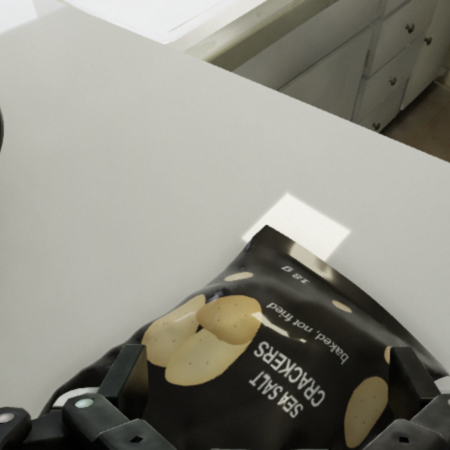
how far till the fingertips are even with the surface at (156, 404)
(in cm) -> It's 0.7 cm.
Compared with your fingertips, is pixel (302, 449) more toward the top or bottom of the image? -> Pixel (302, 449) is nearer the bottom of the image than the fingertips.
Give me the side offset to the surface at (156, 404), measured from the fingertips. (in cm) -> Estimate: 4.4 cm to the left.
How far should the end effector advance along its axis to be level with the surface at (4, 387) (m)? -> Around 0.046 m forward.
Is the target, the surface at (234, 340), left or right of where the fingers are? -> Going by the photo, left.
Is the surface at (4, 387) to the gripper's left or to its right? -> The answer is left.
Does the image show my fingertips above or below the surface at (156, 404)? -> The fingertips appear above the surface at (156, 404) in the image.
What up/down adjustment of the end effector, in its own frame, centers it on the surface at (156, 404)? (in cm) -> Shift 2.4 cm down.
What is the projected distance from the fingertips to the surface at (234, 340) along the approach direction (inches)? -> Around 0.9 in forward.
